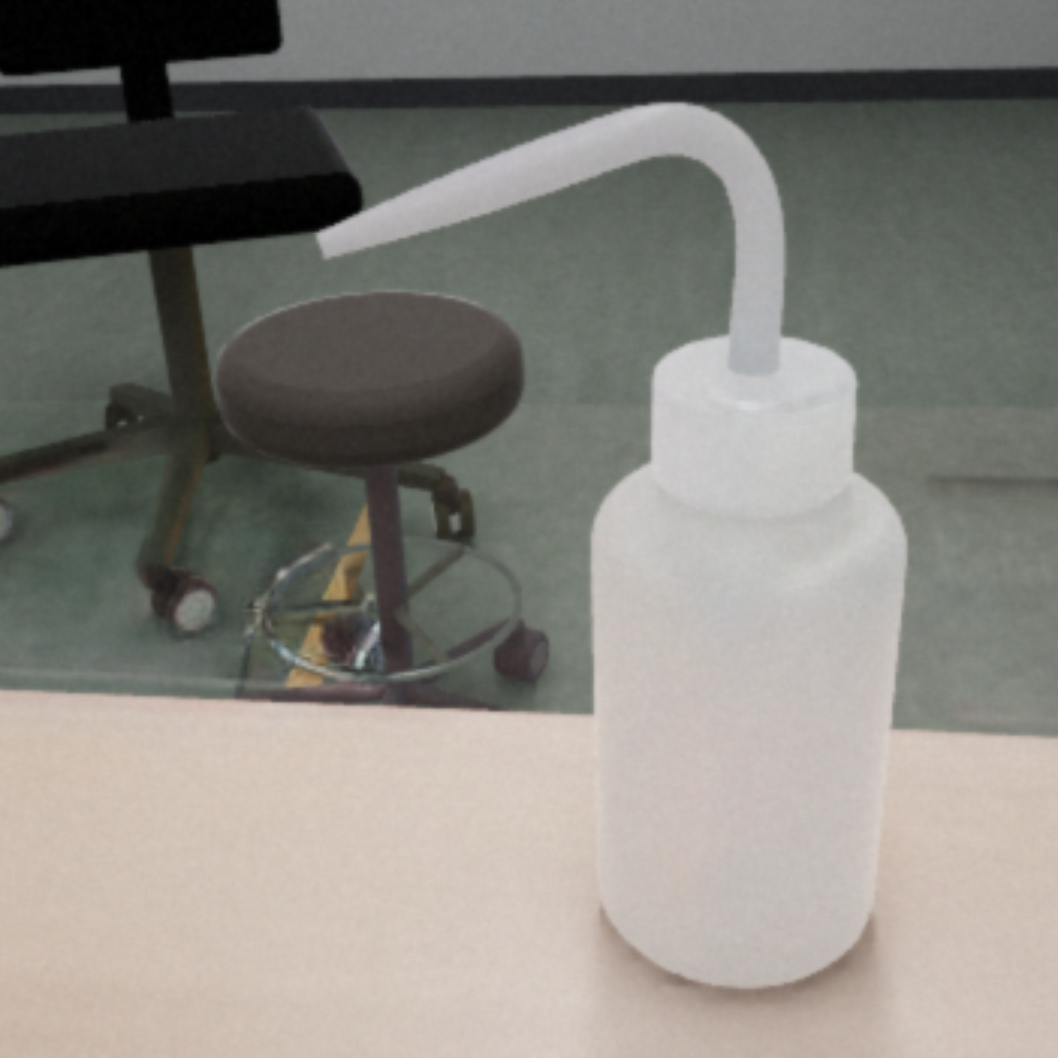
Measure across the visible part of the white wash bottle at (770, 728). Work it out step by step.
True size ≈ 4.9 cm
Opposite edges: (594, 723), (888, 732)
Size in pixels = √((888 − 594)² + (732 − 723)²) = 294 px
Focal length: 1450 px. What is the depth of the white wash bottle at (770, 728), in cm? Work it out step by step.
Depth = focal length × true size / size in pixels = 1450 × 4.9 / 294 = 24.2 cm
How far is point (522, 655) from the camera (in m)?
1.57
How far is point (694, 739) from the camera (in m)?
0.23
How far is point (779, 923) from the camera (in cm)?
24.4
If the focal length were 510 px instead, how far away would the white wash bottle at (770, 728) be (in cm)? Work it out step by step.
Depth = focal length × true size / size in pixels = 510 × 4.9 / 294 = 8.5 cm
